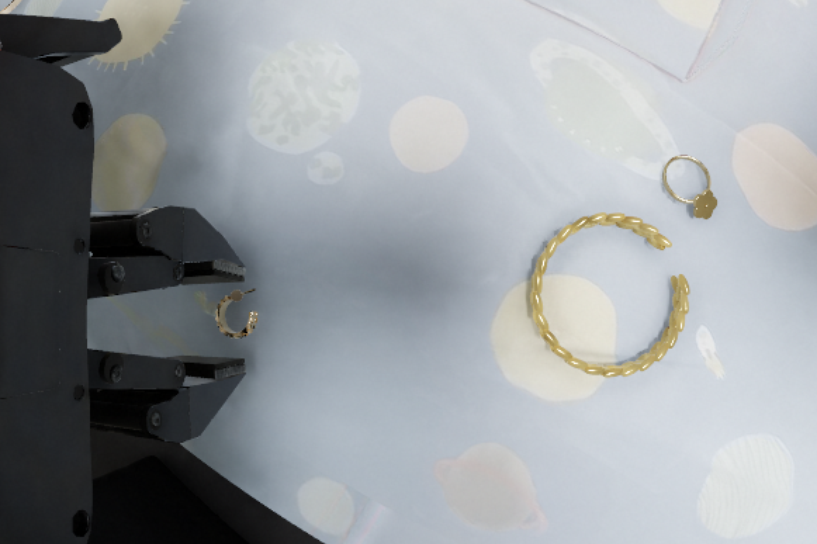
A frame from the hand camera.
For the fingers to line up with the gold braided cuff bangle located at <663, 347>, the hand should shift 15.6 centimetres to the right.
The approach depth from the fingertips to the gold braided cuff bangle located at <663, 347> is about 1.0 centimetres.
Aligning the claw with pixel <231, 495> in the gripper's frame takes 11.4 centimetres to the left and 14.9 centimetres down.
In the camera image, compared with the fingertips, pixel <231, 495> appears lower.
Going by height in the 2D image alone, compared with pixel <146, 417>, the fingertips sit higher.
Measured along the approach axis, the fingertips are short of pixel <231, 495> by 20.4 centimetres.
